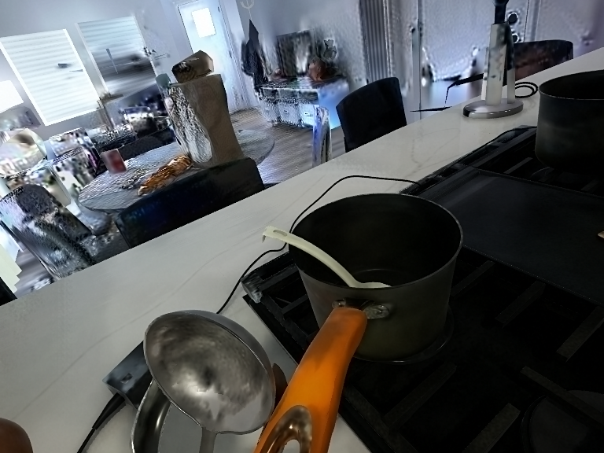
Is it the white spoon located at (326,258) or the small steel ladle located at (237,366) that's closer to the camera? The small steel ladle
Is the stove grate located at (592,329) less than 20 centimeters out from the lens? No
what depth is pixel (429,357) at Approx. 39.3 centimeters
